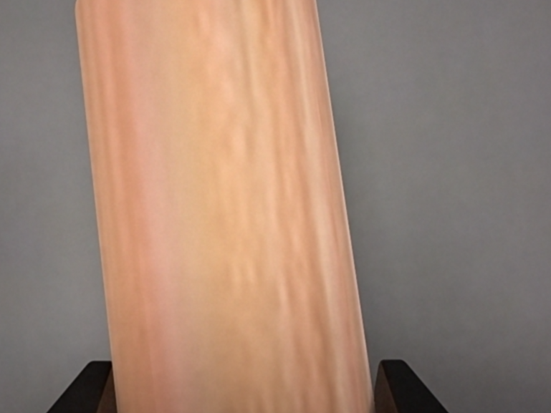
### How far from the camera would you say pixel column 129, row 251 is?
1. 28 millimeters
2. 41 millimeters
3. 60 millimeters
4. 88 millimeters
4. 88 millimeters

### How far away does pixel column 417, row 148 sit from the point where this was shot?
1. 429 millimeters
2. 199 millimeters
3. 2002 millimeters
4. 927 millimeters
2. 199 millimeters

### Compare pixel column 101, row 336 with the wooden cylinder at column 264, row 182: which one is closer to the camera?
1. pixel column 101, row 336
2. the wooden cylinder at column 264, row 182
2. the wooden cylinder at column 264, row 182

